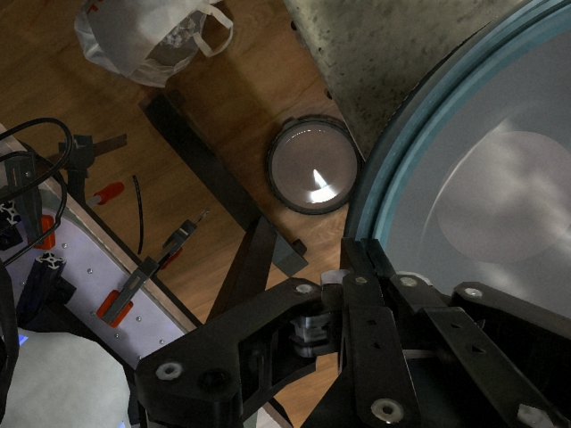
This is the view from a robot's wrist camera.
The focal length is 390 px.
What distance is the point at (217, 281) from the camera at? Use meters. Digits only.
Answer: 1.359
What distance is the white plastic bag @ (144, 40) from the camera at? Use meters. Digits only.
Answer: 0.822
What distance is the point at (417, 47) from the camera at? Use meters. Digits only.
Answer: 0.306
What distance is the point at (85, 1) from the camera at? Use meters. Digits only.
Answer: 0.881
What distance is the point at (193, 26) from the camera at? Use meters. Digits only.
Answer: 0.927
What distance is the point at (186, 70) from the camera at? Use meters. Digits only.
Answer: 1.150
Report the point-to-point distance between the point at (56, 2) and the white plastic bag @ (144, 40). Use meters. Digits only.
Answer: 0.523
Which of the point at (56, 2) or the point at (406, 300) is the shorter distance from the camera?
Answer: point at (406, 300)
